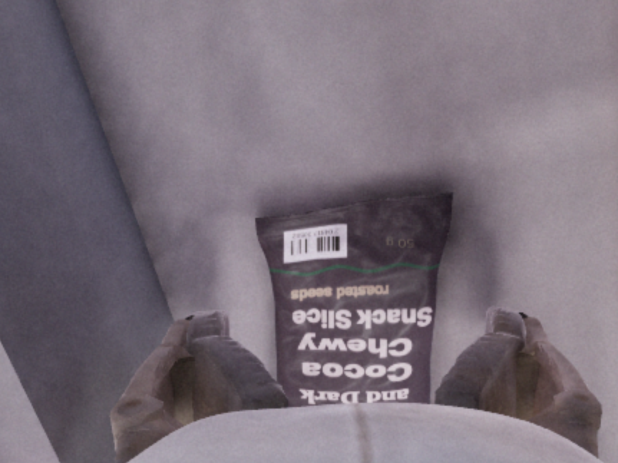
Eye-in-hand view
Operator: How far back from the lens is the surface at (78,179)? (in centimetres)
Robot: about 17.8 centimeters
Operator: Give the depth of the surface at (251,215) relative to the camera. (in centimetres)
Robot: about 20.8 centimeters
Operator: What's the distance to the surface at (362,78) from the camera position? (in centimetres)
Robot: about 18.9 centimeters
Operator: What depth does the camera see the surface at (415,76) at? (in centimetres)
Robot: about 18.7 centimeters
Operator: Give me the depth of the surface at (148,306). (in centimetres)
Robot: about 20.7 centimeters
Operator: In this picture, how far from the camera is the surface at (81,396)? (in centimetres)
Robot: about 15.8 centimeters
